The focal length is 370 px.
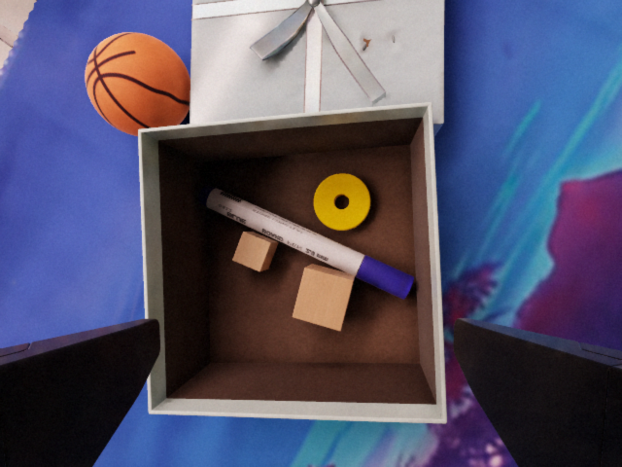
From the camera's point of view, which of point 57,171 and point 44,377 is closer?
point 44,377

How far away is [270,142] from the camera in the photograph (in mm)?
219

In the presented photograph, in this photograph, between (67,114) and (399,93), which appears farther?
(67,114)

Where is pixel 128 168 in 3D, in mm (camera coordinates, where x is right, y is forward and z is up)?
(-131, 269, 46)

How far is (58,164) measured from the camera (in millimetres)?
278

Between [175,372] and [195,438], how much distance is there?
80 mm

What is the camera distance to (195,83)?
0.23 m

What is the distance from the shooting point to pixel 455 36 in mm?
236

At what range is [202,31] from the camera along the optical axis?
0.749 feet

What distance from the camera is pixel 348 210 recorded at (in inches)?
9.31

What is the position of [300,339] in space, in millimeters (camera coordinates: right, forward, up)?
(-7, 249, -70)

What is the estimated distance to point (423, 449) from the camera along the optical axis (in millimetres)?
238

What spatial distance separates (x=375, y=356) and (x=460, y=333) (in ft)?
0.48

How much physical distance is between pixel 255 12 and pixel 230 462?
0.955 ft

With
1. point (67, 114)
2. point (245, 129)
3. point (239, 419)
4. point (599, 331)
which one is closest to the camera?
point (245, 129)

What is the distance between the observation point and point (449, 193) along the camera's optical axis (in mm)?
236

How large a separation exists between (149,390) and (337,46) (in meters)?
0.21
